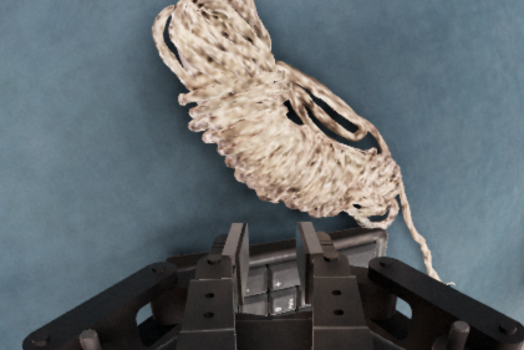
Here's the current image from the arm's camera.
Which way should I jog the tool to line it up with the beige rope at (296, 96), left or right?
Right

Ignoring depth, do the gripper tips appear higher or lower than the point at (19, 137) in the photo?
Lower

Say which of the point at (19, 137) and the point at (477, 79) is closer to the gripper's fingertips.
The point at (19, 137)

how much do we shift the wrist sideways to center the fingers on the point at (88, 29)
Left: 0.090 m

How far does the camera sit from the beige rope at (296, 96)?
0.183 m

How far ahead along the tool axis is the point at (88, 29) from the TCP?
0.015 m

